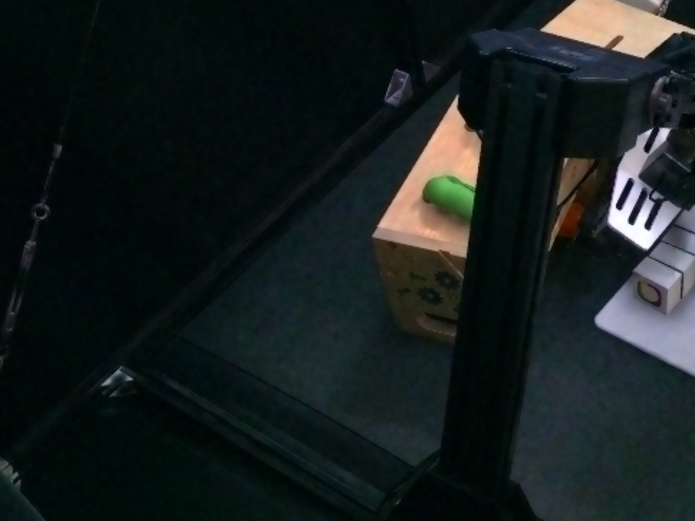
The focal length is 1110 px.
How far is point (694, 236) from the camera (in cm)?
98.4
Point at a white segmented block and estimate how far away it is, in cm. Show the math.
Pixel: (664, 287)
Edges: (633, 274), (680, 298)
Size in pixels = √((680 − 633)² + (298 − 274)²) = 53 px
Actual size ≈ 4.8 cm
Distance from the camera = focal length × actual size / size in pixels = 1110 × 4.8 / 53 = 100.5 cm
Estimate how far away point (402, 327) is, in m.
1.002
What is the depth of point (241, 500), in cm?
91.0
